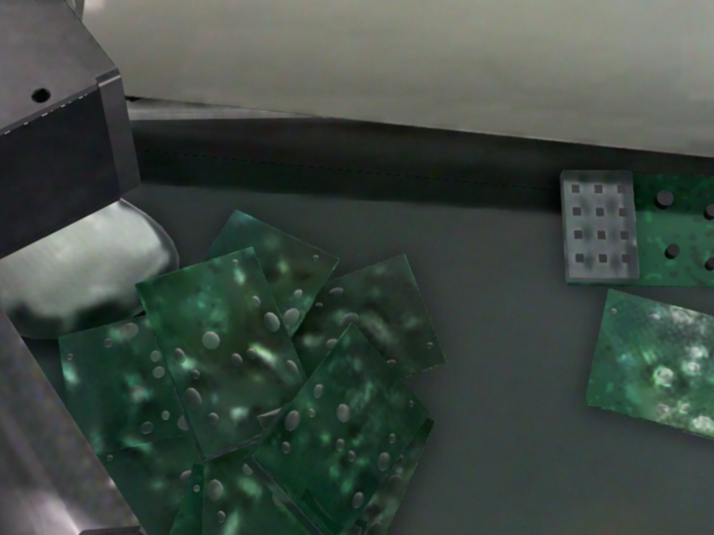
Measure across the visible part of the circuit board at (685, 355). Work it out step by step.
Physical span: about 5.6 cm
Edges: (667, 426), (697, 312)
Apparent span = sqrt((697 - 667)^2 + (426 - 312)^2) = 118 px
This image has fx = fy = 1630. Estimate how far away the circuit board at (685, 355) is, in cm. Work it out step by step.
Distance = focal length * physical span / apparent span = 1630 * 5.6 / 118 = 77.4 cm
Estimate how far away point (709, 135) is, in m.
0.764
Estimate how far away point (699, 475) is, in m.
0.732
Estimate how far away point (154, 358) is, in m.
0.718
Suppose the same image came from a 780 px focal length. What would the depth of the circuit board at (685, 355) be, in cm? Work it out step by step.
Distance = focal length * physical span / apparent span = 780 * 5.6 / 118 = 37.0 cm
